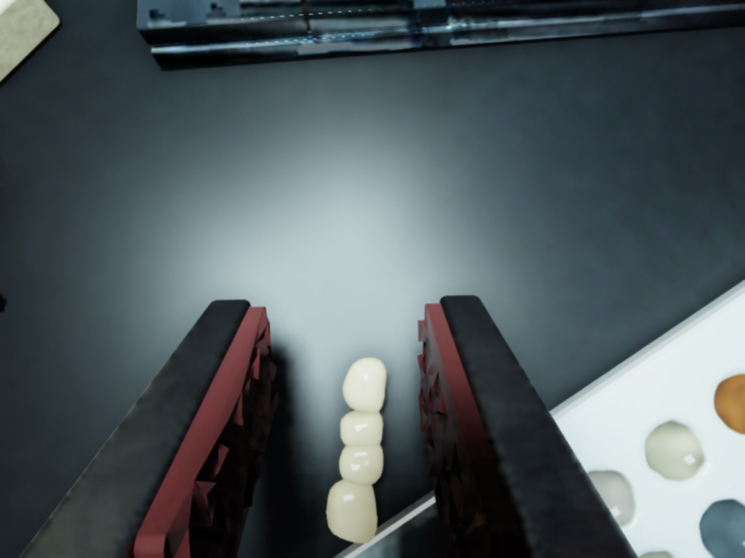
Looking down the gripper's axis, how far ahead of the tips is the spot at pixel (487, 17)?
0.041 m along the approach axis.

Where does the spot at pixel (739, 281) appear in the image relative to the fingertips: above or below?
The spot at pixel (739, 281) appears above the fingertips in the image.

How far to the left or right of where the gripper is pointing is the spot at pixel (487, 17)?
0.025 m right to line up with the spot at pixel (487, 17).

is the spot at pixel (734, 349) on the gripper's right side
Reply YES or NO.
YES

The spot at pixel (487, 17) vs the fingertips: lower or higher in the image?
In the image, the spot at pixel (487, 17) appears higher than the fingertips.

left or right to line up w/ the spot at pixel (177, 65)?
Left, judging by the image.

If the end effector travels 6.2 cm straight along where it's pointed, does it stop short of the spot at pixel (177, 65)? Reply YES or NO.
NO

